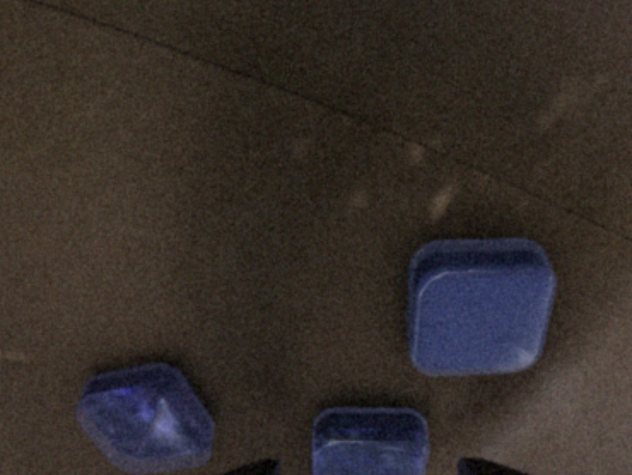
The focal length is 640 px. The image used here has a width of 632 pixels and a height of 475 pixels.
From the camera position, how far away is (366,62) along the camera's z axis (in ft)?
0.43

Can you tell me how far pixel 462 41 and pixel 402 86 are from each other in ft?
0.05

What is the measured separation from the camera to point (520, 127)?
0.14m

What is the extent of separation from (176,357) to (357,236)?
0.07 metres

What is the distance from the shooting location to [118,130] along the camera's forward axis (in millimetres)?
143

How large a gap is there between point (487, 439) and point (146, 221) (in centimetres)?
13.0

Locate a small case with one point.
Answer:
(480, 310)

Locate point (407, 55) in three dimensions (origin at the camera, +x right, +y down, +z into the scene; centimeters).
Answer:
(1.9, -3.9, 13.1)

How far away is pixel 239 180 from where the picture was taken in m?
0.15

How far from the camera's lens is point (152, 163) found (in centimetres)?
14.7

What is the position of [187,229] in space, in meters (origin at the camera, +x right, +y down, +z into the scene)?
(-0.032, -0.002, 0.157)

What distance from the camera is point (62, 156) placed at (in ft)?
0.48

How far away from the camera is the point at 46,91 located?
137 mm

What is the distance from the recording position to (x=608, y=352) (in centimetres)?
17.7
